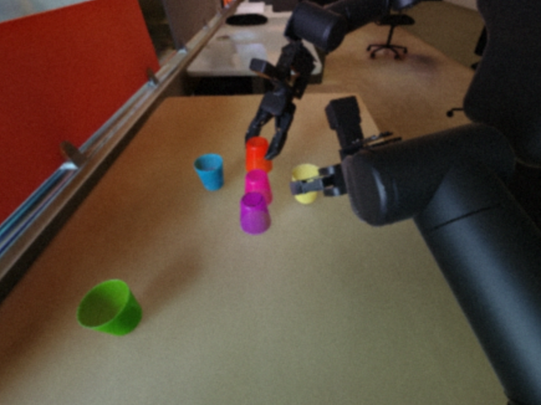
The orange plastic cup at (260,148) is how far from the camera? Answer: 24.2 inches.
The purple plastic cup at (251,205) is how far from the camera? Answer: 21.1 inches.
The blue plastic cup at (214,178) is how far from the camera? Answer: 25.8 inches.
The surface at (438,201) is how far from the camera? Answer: 7.7 inches.
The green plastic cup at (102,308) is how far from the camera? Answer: 17.6 inches.
